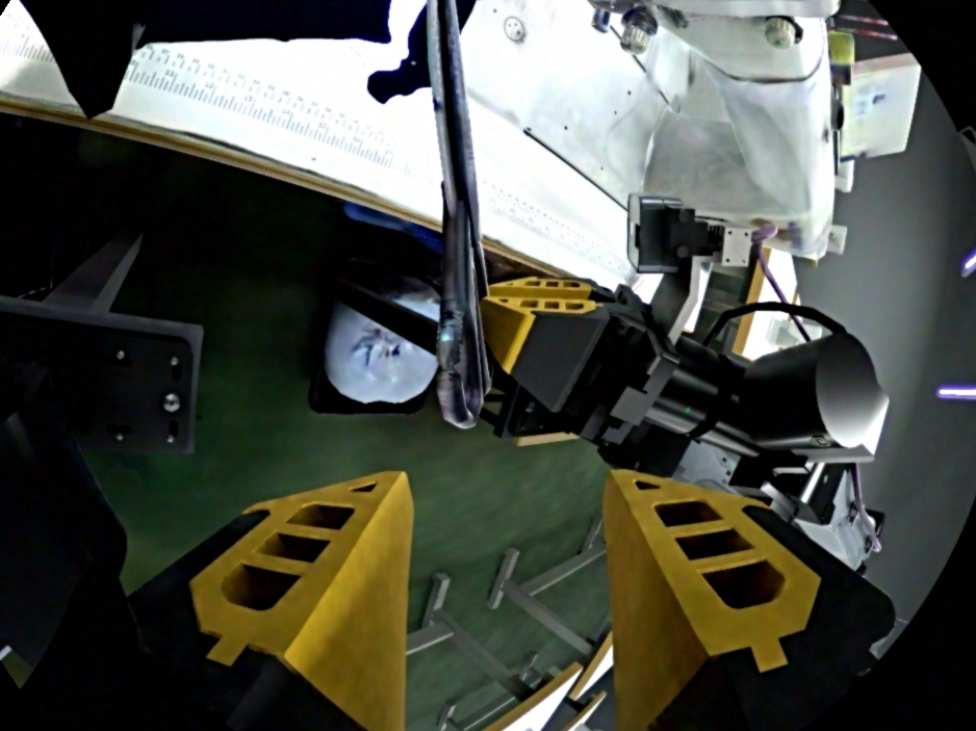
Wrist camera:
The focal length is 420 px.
Question: How far must the end effector travel sideways and vertically to aim directly at the black scissors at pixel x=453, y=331?
Answer: 2.3 cm left, 0.1 cm up

Question: Determine the axial distance between the fingertips and the black scissors.
Answer: roughly 8.6 cm

Question: am i left of the spot at pixel x=546, y=79
(yes/no)
Answer: yes

